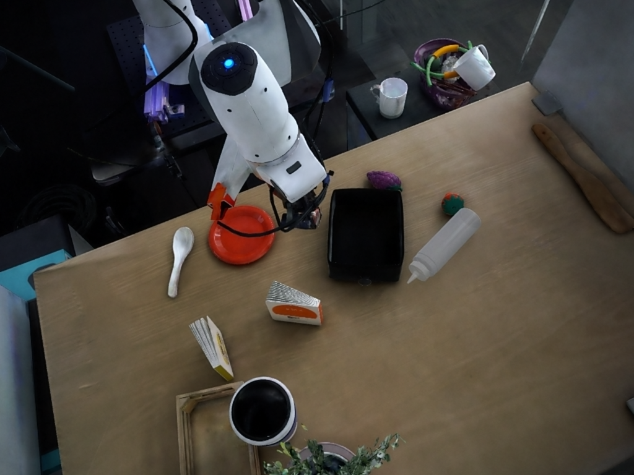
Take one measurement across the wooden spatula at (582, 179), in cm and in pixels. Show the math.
Physical size ≈ 29.7 cm
Opposite edges: (534, 123), (628, 231)
Size in the image = √((628 − 534)² + (231 − 123)²) = 143 px
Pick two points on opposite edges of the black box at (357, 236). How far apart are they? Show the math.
Physical size ≈ 14.0 cm
Opposite edges: (328, 236), (404, 236)
Size in the image = 404 − 328 = 76 px
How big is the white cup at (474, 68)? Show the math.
Physical size ≈ 8.4 cm
Opposite edges: (464, 79), (488, 56)
Size in the image = √((488 − 464)² + (79 − 56)²) = 33 px
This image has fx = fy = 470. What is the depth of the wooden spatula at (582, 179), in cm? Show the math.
Depth = focal length × physical size / size in the image = 470 × 29.7 / 143 = 97.6 cm
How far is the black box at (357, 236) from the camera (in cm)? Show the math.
Depth = focal length × physical size / size in the image = 470 × 14.0 / 76 = 86.6 cm
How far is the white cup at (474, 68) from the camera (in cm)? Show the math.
Depth = focal length × physical size / size in the image = 470 × 8.4 / 33 = 119.6 cm
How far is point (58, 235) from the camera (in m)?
1.186
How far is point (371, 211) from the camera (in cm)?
96.0
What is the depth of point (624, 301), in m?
0.851
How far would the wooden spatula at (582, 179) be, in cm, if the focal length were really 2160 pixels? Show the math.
Depth = focal length × physical size / size in the image = 2160 × 29.7 / 143 = 448.6 cm
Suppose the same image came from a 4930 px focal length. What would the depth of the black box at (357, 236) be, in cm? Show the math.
Depth = focal length × physical size / size in the image = 4930 × 14.0 / 76 = 908.2 cm
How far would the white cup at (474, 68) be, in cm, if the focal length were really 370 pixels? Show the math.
Depth = focal length × physical size / size in the image = 370 × 8.4 / 33 = 94.2 cm
